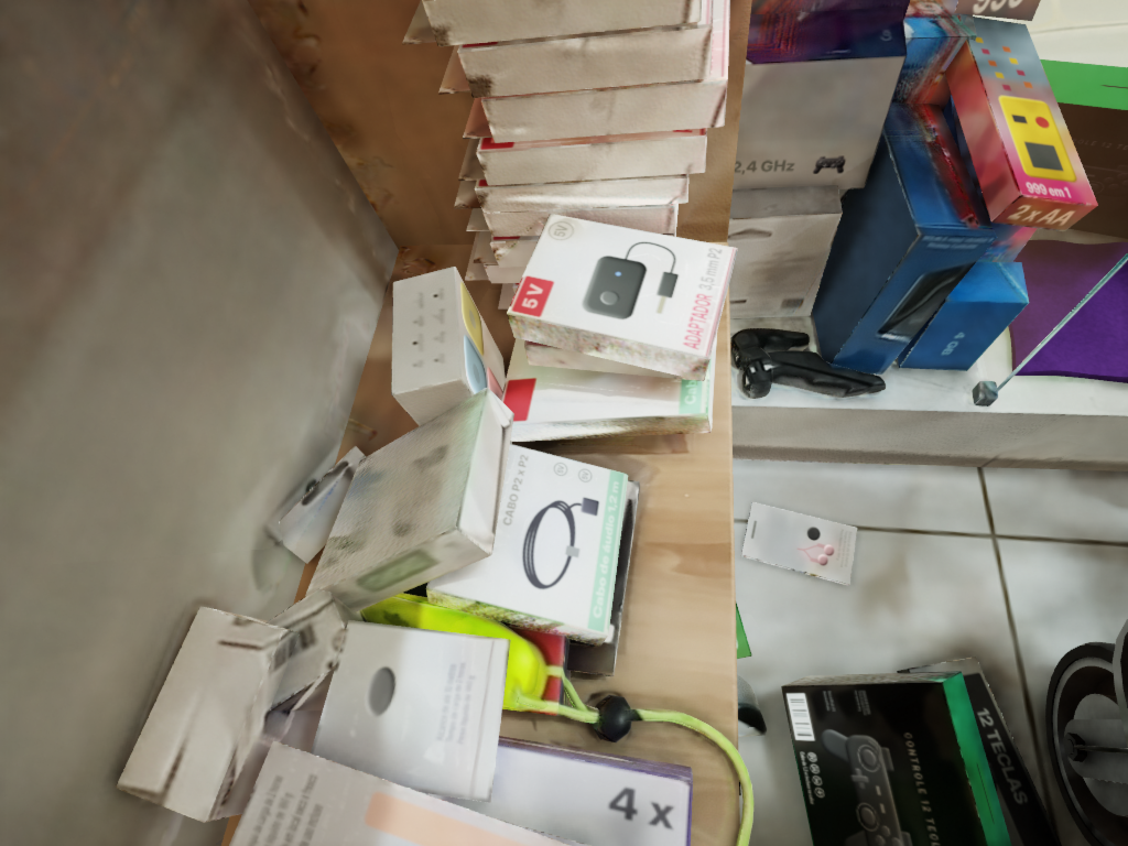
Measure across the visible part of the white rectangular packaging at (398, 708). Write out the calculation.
Real size ≈ 7.0 cm
Opposite edges: (326, 699), (501, 721)
Size in the image = √((501 - 326)² + (721 - 699)²) = 176 px
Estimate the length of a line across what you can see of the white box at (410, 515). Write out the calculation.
Real size ≈ 10.2 cm
Opposite edges: (313, 572), (507, 460)
Size in the image = √((507 - 313)² + (572 - 460)²) = 224 px
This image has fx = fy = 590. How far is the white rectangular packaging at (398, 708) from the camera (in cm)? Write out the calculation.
Distance from the camera = focal length × real size / size in the image = 590 × 7.0 / 176 = 23.5 cm
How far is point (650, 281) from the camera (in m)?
0.280
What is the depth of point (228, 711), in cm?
22.8
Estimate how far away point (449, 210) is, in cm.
39.8
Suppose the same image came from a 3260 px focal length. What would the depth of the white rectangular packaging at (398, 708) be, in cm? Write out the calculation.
Distance from the camera = focal length × real size / size in the image = 3260 × 7.0 / 176 = 129.7 cm
